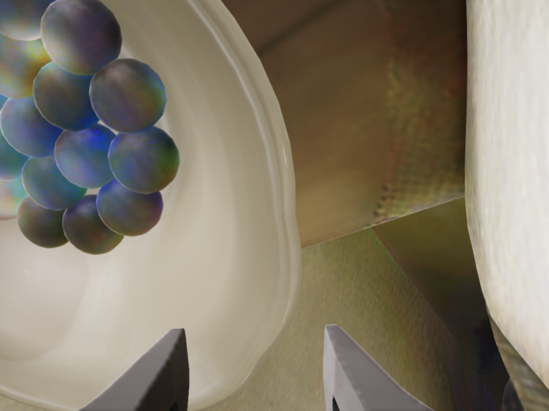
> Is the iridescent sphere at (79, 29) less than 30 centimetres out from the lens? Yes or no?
Yes.
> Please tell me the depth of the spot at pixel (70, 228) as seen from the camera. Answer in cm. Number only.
19.8
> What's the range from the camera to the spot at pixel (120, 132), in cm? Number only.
17.0
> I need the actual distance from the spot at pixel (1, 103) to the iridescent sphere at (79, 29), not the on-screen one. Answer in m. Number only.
0.051
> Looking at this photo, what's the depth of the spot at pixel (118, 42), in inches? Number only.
6.3
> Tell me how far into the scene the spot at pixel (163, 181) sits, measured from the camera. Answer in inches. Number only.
6.9
